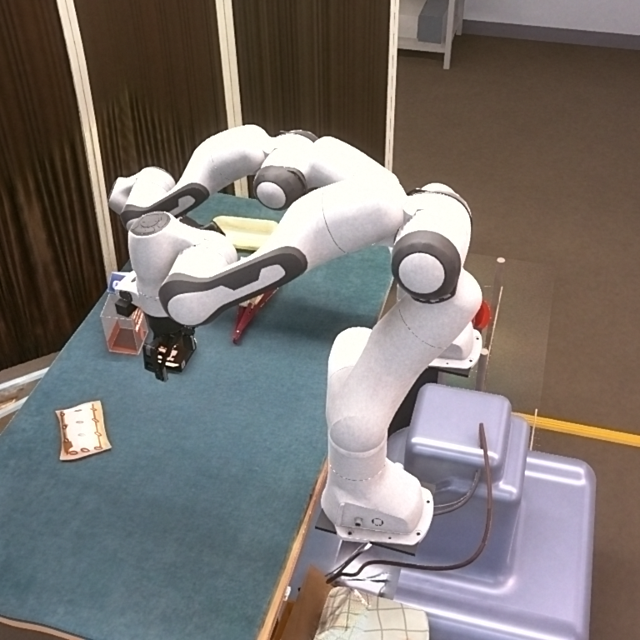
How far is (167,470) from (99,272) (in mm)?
1043

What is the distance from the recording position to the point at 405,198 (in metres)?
1.321

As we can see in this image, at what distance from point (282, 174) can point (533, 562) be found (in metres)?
1.076

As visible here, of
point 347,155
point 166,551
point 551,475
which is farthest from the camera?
point 551,475

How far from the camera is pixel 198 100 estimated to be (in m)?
2.597

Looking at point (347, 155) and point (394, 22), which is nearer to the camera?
point (347, 155)

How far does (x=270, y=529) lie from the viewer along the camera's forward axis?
171.6cm

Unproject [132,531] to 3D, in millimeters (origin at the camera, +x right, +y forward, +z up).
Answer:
(-371, 1719, -417)

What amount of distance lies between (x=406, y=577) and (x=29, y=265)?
1411 millimetres

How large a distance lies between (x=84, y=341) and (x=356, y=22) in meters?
1.272

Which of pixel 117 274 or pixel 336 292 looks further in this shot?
pixel 336 292

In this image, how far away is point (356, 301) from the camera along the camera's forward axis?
2223mm

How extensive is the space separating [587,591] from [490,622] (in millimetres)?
260

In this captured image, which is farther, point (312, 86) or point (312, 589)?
point (312, 86)

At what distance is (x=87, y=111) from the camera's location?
228.7 centimetres

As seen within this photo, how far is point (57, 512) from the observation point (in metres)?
1.757

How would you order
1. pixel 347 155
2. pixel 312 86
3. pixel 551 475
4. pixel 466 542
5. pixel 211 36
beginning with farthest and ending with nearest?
pixel 312 86, pixel 211 36, pixel 551 475, pixel 466 542, pixel 347 155

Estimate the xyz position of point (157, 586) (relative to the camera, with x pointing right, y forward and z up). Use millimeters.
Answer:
(-304, 1628, -498)

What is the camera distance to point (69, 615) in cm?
158.7

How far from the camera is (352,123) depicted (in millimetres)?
2850

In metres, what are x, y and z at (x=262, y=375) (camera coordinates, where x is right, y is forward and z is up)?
(-0.133, 2.033, -0.129)

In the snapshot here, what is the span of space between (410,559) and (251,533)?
50.6 centimetres

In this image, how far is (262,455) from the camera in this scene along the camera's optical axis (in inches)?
73.05
